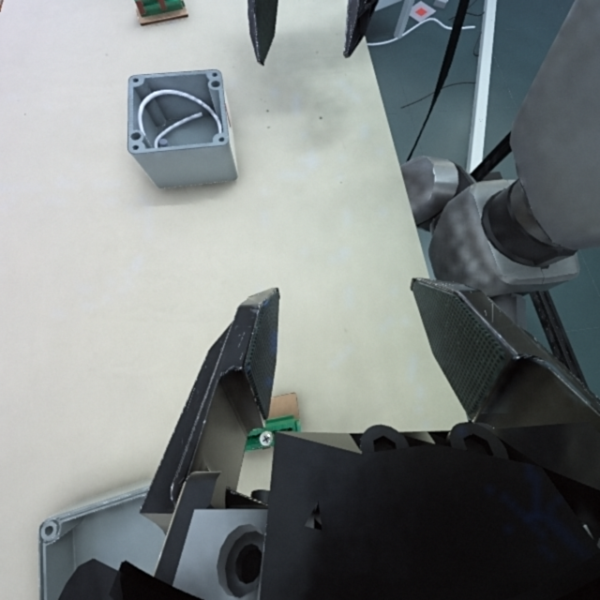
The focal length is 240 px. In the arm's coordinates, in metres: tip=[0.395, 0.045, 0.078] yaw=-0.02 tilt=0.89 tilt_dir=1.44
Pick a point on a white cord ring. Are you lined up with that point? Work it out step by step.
White cord ring: at (175, 92)
Where the gripper would land if it went straight down: (319, 321)
Gap right in the image ≈ -0.113 m
Gap up in the image ≈ 0.199 m
Image right, in the arm's axes = (cos(yaw), sin(yaw)) = (cos(-0.02), sin(-0.02)) = (1.000, -0.020)
Image up, in the arm's axes = (-sin(yaw), cos(yaw)) = (0.020, 1.000)
Move = gap right × image right + gap up × image up = -0.113 × (1.000, -0.020) + 0.199 × (0.020, 1.000) = (-0.109, 0.201) m
Goal = tip + move = (0.395, 0.045) + (-0.109, 0.201) = (0.286, 0.246) m
Distance to move = √((-0.109)² + 0.201²) = 0.229 m
Lined up (within 0.02 m)? 0.229 ≥ 0.02, so no
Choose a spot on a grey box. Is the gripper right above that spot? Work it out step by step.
Grey box: at (207, 156)
Where the gripper would land if it went straight down: (319, 321)
Gap right in the image ≈ -0.083 m
Gap up in the image ≈ 0.129 m
Image right, in the arm's axes = (cos(yaw), sin(yaw)) = (cos(-0.02), sin(-0.02)) = (1.000, -0.020)
Image up, in the arm's axes = (-sin(yaw), cos(yaw)) = (0.020, 1.000)
Move = gap right × image right + gap up × image up = -0.083 × (1.000, -0.020) + 0.129 × (0.020, 1.000) = (-0.080, 0.131) m
Goal = tip + move = (0.395, 0.045) + (-0.080, 0.131) = (0.315, 0.176) m
Distance to move = √((-0.080)² + 0.131²) = 0.153 m
Lined up (within 0.02 m)? 0.153 ≥ 0.02, so no
